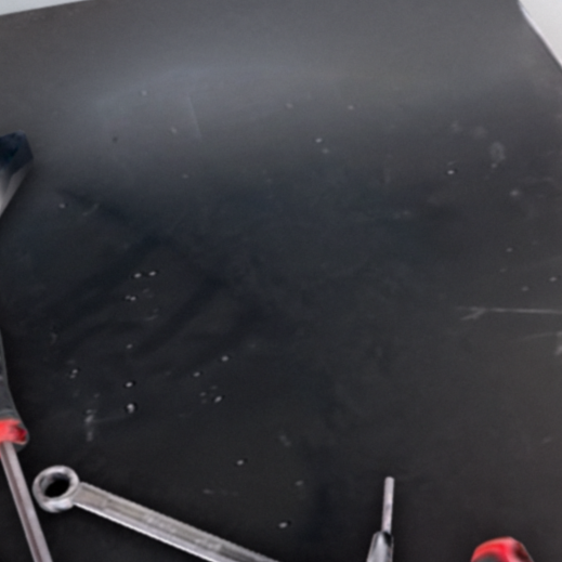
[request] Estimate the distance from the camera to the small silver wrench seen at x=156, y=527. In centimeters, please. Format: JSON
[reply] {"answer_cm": 41.7}
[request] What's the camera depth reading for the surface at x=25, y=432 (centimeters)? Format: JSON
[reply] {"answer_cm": 44.2}
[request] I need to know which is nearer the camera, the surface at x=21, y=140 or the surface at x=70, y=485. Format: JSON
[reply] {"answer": "surface at x=70, y=485"}
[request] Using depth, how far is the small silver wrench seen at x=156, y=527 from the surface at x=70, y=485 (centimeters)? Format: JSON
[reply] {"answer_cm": 4.4}
